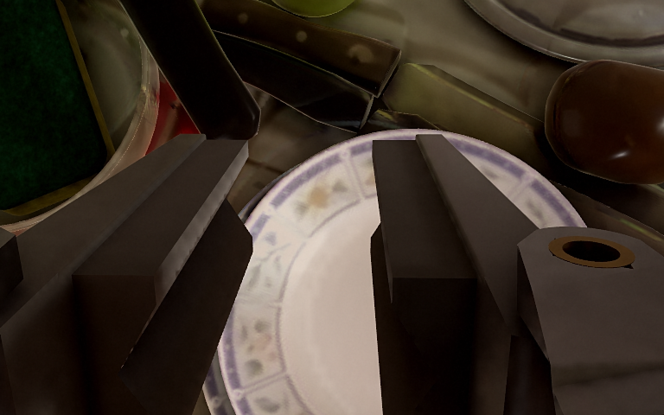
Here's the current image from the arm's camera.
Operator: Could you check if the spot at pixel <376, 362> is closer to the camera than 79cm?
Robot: yes
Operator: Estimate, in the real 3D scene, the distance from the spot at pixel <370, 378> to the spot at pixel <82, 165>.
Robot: Estimated: 18.0cm.
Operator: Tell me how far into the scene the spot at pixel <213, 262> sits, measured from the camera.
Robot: Its depth is about 9.4cm.
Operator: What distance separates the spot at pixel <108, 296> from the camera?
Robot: The camera is 5.8cm from the spot at pixel <108, 296>.
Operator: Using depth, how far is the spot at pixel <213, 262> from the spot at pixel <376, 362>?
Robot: 23.7cm
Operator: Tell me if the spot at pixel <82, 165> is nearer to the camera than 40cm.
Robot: yes
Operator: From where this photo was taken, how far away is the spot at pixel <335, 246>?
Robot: 32.3cm or so.
